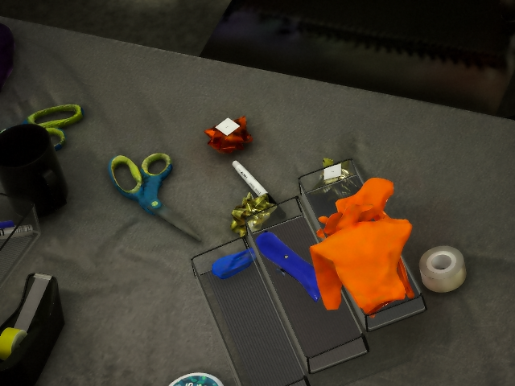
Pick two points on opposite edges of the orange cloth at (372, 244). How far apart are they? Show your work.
Real size ≈ 11.5 cm
Opposite edges: (312, 258), (408, 237)
Size in pixels = √((408 - 312)² + (258 - 237)²) = 98 px
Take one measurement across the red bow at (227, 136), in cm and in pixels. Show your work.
Real size ≈ 5.4 cm
Opposite edges: (207, 143), (246, 130)
Size in pixels = √((246 - 207)² + (143 - 130)²) = 41 px
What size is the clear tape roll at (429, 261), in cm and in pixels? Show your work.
Real size ≈ 5.4 cm
Opposite edges: (420, 273), (465, 264)
Size in pixels = √((465 - 420)² + (273 - 264)²) = 46 px
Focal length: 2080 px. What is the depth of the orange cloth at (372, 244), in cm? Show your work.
Distance = focal length · real size / size in pixels = 2080 · 11.5 / 98 = 244.1 cm
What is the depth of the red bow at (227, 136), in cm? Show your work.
Distance = focal length · real size / size in pixels = 2080 · 5.4 / 41 = 274.0 cm
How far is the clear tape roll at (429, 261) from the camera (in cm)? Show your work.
Distance = focal length · real size / size in pixels = 2080 · 5.4 / 46 = 244.2 cm
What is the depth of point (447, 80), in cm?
315.1
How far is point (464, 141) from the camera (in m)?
2.69
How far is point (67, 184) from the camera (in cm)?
275.2
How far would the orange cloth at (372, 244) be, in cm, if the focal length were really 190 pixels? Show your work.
Distance = focal length · real size / size in pixels = 190 · 11.5 / 98 = 22.3 cm
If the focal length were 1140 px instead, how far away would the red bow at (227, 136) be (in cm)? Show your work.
Distance = focal length · real size / size in pixels = 1140 · 5.4 / 41 = 150.1 cm
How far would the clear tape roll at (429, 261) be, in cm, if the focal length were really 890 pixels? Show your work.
Distance = focal length · real size / size in pixels = 890 · 5.4 / 46 = 104.5 cm
